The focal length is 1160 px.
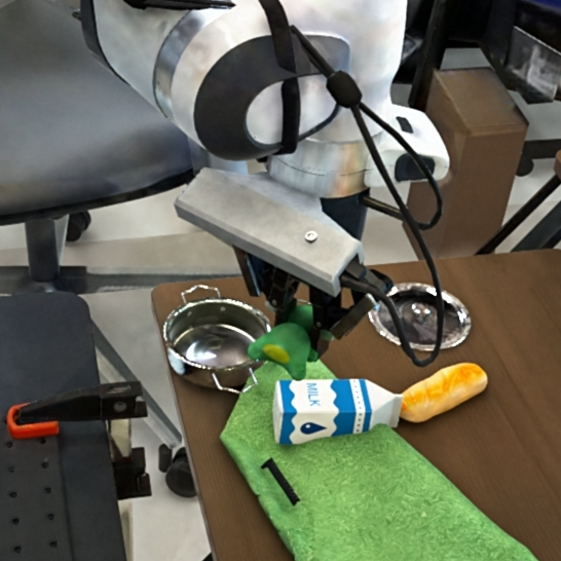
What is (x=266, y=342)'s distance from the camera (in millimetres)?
927

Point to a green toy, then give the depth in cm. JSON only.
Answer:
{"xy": [290, 337], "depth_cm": 92.2}

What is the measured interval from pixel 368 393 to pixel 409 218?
0.280m

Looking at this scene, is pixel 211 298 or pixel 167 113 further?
pixel 211 298

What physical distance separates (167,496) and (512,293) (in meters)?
0.858

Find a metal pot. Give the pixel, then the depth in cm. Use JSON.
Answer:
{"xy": [211, 343], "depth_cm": 107.0}

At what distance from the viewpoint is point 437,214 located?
773mm

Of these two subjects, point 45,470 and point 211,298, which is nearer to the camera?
point 45,470

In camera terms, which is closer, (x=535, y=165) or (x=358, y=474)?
(x=358, y=474)

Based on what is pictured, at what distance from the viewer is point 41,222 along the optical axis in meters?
1.866

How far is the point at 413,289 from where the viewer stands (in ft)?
3.798

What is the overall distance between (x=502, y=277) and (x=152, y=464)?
88.4cm

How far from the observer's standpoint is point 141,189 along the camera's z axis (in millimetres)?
1663

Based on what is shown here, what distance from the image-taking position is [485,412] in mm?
1031

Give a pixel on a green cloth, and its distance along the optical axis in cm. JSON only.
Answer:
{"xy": [379, 523], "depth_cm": 91.8}

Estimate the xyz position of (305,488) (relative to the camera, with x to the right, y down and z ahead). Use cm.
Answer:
(2.0, 16.7, 94.0)

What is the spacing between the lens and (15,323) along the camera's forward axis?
1.037m

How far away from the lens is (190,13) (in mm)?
711

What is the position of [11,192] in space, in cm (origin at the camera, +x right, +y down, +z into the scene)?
(-36.2, -11.8, 156.8)

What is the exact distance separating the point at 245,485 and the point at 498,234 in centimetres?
42.3

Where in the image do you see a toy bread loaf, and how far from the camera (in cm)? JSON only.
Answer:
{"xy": [456, 380], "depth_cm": 102.7}
